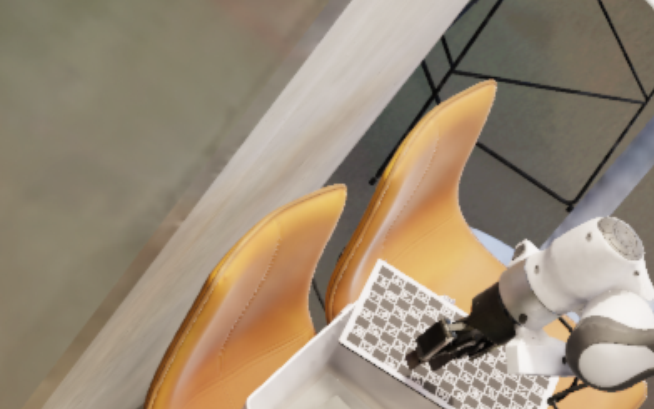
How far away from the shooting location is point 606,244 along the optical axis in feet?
14.050

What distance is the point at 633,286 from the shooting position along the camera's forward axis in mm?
4323

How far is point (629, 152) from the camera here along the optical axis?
5.768 meters

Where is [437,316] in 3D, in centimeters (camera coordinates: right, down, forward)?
(15.2, 15.3, 467.6)

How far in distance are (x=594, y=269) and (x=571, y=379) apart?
75.0cm

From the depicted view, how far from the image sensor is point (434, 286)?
501.6 centimetres

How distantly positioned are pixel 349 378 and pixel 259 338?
15.2 centimetres

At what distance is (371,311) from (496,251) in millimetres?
1717

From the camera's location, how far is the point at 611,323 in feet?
13.974

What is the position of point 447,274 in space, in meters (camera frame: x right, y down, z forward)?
(0.178, 0.103, 5.040)

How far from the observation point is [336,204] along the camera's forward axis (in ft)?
15.056

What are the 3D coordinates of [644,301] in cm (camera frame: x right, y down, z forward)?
(40.3, 12.3, 432.9)

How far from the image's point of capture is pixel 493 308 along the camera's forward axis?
4.379m

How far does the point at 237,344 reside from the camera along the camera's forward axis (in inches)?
182.54

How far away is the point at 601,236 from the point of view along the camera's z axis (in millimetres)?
4288

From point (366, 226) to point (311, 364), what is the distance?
0.213 m
